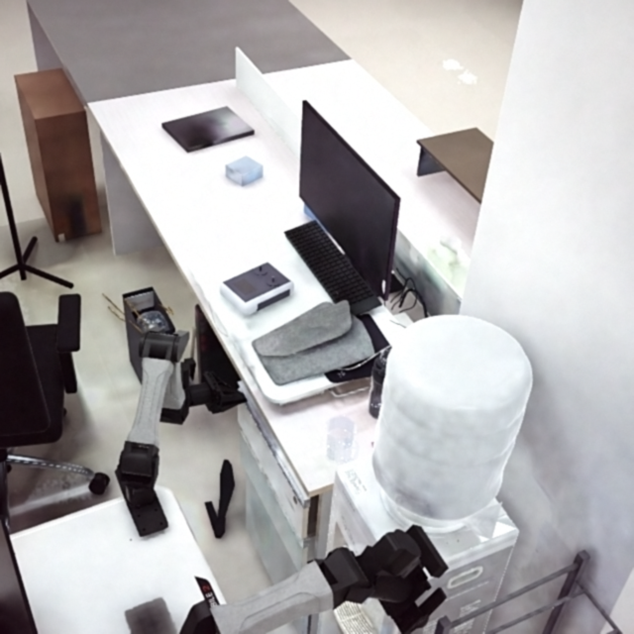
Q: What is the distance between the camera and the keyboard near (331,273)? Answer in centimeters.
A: The distance between the lens and the keyboard near (331,273) is 260 cm.
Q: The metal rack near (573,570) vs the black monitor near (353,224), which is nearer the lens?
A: Between the metal rack near (573,570) and the black monitor near (353,224), the one that comes first in depth is the metal rack.
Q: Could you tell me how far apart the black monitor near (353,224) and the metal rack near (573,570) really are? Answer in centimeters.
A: A string stretched from the black monitor near (353,224) to the metal rack near (573,570) would measure 116 cm.
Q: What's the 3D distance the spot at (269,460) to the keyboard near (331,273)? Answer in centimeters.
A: The distance of the spot at (269,460) from the keyboard near (331,273) is about 60 cm.
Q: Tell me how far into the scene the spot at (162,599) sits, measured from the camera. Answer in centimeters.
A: By my estimate, the spot at (162,599) is 187 cm from the camera.
